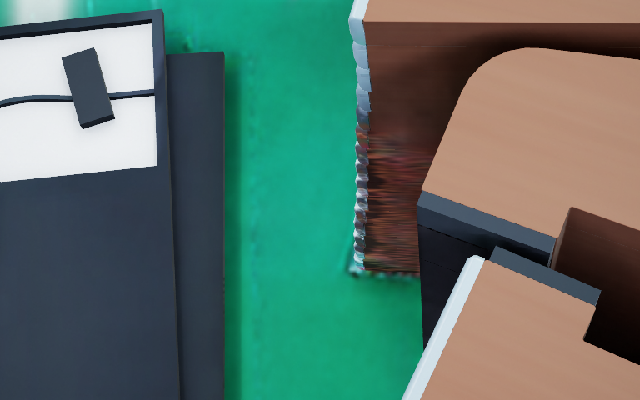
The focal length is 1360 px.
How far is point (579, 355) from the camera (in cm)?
33.2
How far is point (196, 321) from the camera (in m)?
0.567
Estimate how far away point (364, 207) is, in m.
0.508
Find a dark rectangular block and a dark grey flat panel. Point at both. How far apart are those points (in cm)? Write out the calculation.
Dark rectangular block: at (83, 92), depth ≈ 60.1 cm
Dark grey flat panel: at (191, 111), depth ≈ 60.0 cm
Gap across the image ≈ 4.8 cm
Depth gap = 60.1 - 60.0 = 0.1 cm
Distance = √(gap across the image² + depth gap²) = √(4.8² + 0.1²) = 4.8 cm
